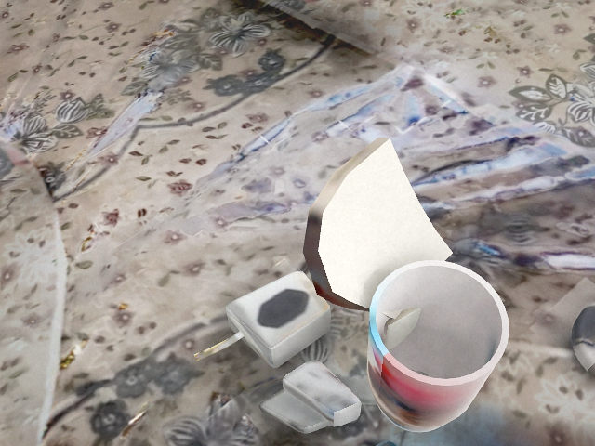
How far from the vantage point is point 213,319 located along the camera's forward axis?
1.304 feet

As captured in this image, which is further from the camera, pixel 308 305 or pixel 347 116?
pixel 347 116

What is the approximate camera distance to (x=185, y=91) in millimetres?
509

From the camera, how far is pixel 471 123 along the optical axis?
479 mm

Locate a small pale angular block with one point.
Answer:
(300, 400)

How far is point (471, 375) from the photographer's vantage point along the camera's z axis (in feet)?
0.88

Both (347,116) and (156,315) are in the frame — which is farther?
(347,116)

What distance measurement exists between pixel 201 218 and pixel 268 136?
84mm

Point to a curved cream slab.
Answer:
(340, 247)

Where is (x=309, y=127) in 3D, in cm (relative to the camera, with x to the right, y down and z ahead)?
(0.9, -7.0, 48.3)

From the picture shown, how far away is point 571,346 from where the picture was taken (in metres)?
0.38

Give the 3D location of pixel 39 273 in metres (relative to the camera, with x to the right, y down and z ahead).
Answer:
(-0.165, 0.032, 0.420)

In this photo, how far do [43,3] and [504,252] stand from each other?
1.456 feet

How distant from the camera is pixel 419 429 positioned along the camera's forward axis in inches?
13.02

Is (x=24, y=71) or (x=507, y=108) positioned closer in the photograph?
(x=507, y=108)

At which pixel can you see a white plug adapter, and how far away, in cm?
(302, 319), 36.0 cm

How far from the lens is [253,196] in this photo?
44.9 cm

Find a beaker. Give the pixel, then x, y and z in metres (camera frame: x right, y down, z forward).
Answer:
(416,382), at (0.049, 0.065, 0.269)

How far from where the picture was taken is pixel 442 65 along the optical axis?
0.51 meters

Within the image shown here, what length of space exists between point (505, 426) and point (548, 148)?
0.21 meters

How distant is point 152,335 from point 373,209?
0.17m
